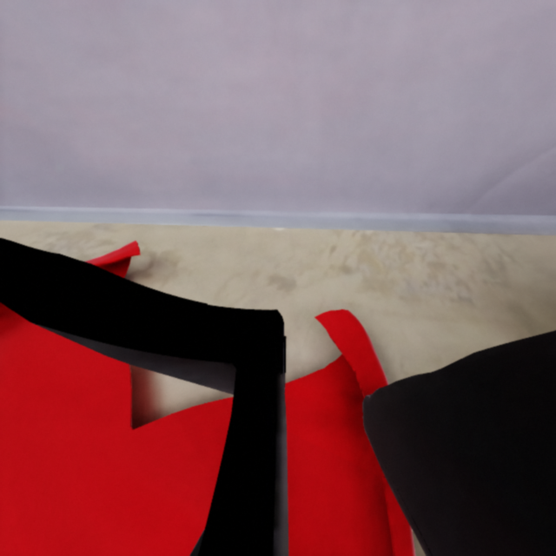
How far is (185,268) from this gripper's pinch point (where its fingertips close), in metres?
0.15

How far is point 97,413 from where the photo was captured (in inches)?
3.86

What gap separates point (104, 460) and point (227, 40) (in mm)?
254

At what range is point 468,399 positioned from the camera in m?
0.03

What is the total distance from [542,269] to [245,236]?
0.26m

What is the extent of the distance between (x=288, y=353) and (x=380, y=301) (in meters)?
0.08

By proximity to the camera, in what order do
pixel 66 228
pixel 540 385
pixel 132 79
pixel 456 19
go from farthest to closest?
pixel 66 228, pixel 132 79, pixel 456 19, pixel 540 385

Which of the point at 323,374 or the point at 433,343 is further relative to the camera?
the point at 433,343

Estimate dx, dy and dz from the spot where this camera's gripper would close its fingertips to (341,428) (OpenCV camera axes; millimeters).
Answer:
(17, 40, 35)

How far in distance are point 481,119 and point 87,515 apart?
35.1cm

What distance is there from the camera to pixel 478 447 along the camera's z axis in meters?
0.03

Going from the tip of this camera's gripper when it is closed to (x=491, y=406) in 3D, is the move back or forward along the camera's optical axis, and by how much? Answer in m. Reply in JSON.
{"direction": "back", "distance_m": 0.039}

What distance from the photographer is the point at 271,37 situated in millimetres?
140

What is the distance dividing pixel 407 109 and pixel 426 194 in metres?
0.10

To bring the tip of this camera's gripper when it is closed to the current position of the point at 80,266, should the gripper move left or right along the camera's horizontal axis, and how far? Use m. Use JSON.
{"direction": "left", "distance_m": 0.028}

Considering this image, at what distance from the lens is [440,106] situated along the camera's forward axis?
16.6cm

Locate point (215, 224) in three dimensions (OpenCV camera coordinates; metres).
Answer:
(-0.071, -0.061, 0.232)

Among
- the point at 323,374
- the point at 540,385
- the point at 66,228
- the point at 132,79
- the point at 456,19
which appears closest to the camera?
the point at 540,385

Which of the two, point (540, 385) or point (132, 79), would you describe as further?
point (132, 79)

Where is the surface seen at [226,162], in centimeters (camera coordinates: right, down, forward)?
(-5.3, -11.7, 20.6)

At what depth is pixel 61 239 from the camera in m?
0.20

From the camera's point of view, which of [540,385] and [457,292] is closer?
[540,385]

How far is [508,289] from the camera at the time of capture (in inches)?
6.31

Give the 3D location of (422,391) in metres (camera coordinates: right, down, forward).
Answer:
(0.028, 0.022, 0.038)

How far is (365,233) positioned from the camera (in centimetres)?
20.1

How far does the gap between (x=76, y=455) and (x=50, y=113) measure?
0.26 meters

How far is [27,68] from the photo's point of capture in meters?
0.15
